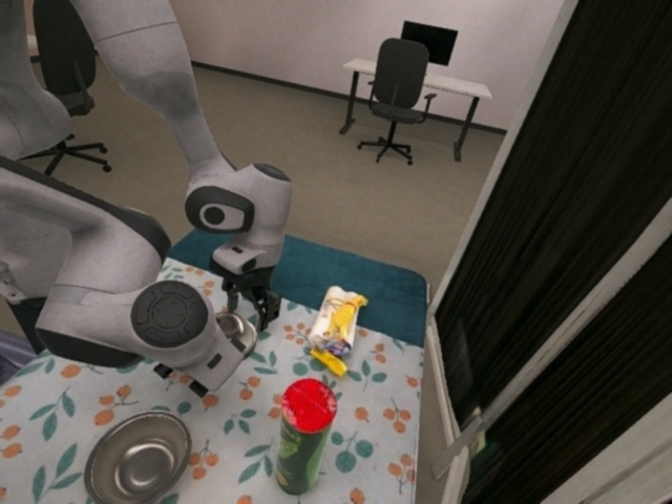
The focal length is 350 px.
Compute the depth of the steel bowl at (150, 452) in camera coordinates.
539 millimeters
In this photo, does the yellow rubber chicken at (340, 321) lie less than 400 millimeters from the point the shot was taken from? (yes/no)
No
the depth at the point at (397, 469)?
573 millimeters
Is distance camera to the point at (606, 461) smaller than 300 millimeters? (yes/no)
No
